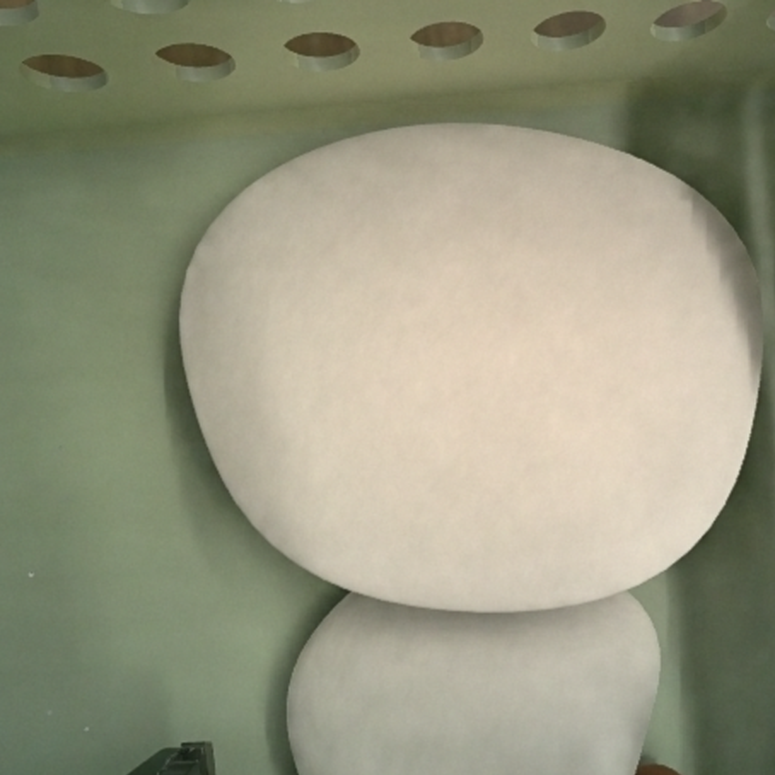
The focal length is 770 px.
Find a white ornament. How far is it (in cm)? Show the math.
Pixel: (518, 367)
Endpoints: (218, 471), (739, 471)
Span in the image = 739 - 218 = 521 px
True span ~ 6.3 cm
Depth = focal length * true span / span in the image = 770 * 6.3 / 521 = 9.3 cm
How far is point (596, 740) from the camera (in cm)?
9.8
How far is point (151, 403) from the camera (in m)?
0.112
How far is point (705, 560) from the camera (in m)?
0.117
